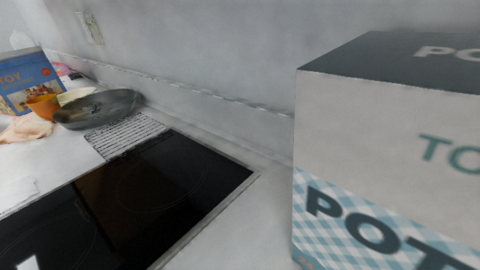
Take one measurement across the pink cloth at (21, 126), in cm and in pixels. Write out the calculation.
Real size ≈ 15.4 cm
Edges: (4, 129), (53, 122)
Size in pixels = √((53 − 4)² + (129 − 122)²) = 49 px
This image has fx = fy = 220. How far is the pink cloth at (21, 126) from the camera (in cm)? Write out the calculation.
Depth = focal length × real size / size in pixels = 220 × 15.4 / 49 = 69.1 cm
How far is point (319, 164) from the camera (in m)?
0.162
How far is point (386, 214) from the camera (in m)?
0.142
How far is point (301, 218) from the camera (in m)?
0.212
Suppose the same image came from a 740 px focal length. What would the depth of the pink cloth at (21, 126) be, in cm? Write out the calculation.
Depth = focal length × real size / size in pixels = 740 × 15.4 / 49 = 232.6 cm
